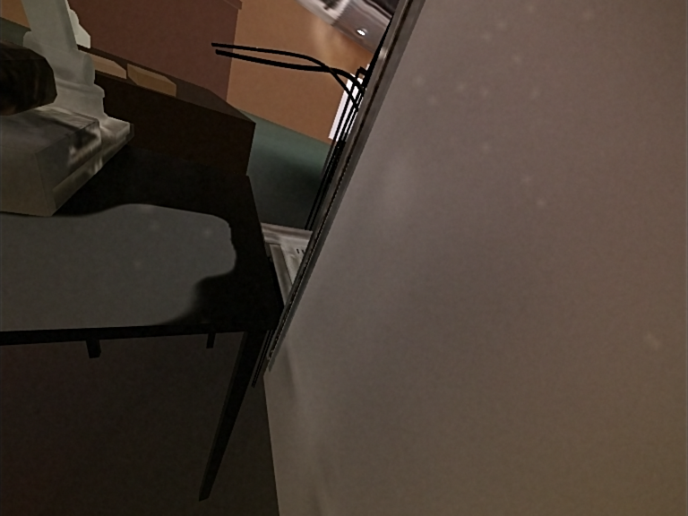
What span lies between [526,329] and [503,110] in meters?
0.088

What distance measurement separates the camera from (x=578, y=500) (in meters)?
0.070

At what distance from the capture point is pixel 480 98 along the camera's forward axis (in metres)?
0.110

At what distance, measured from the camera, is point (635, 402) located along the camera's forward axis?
0.206ft

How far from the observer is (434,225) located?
0.124 m

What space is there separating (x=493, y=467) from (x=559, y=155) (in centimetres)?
11.4

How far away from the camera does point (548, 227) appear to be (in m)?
0.083

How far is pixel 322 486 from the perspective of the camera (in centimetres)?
18.8

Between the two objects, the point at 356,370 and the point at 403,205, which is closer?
the point at 403,205

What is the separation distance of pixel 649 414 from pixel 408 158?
0.136 m

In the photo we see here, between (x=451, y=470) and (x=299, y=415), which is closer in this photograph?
(x=451, y=470)

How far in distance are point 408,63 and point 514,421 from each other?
198mm

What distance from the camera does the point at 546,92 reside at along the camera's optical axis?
3.45 inches

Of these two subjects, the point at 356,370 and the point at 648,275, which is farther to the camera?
the point at 356,370

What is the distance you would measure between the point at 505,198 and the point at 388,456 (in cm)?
14.4

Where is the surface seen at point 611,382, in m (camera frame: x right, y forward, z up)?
(0.074, 0.067, -0.035)

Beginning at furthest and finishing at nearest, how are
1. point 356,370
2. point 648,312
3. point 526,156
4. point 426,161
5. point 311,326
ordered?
point 311,326, point 356,370, point 426,161, point 526,156, point 648,312

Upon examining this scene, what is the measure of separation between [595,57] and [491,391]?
11.9cm

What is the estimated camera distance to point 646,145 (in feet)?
0.217

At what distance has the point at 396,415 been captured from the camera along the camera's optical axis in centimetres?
13.1

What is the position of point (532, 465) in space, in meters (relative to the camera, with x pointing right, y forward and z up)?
(0.062, 0.079, -0.068)

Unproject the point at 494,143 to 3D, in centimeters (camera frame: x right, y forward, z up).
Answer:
(6.4, 10.2, 4.8)

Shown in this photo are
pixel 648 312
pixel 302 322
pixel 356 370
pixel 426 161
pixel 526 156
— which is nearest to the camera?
pixel 648 312
